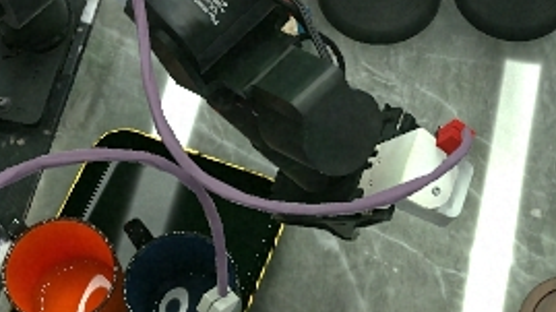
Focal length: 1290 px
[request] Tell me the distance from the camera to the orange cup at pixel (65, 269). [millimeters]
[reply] 1107 mm
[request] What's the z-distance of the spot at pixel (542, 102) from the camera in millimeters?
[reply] 1162 mm
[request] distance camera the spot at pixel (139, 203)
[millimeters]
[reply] 1138 mm
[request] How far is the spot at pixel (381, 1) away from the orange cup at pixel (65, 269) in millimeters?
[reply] 372 mm
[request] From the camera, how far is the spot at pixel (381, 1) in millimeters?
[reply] 1189 mm
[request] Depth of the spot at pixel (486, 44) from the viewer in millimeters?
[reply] 1189 mm
